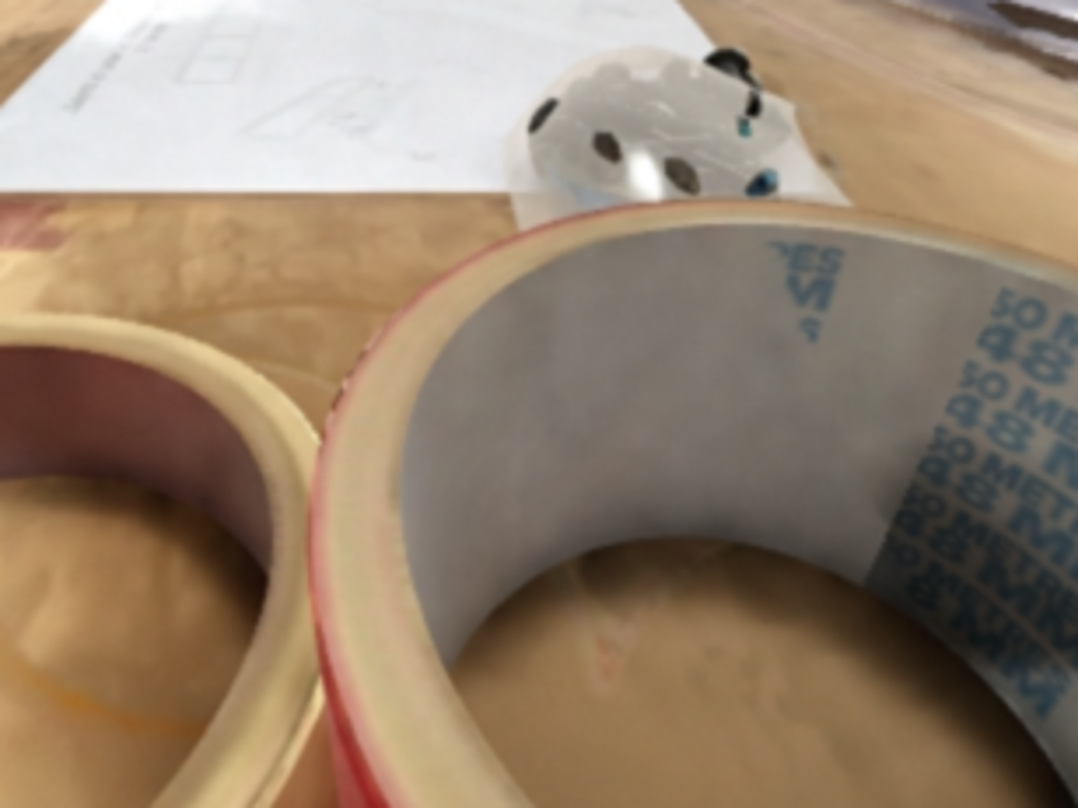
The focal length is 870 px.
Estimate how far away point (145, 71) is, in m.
0.26
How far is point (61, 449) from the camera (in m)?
0.13
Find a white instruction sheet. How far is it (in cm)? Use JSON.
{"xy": [393, 92], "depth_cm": 25.4}
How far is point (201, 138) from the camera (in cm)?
22.3
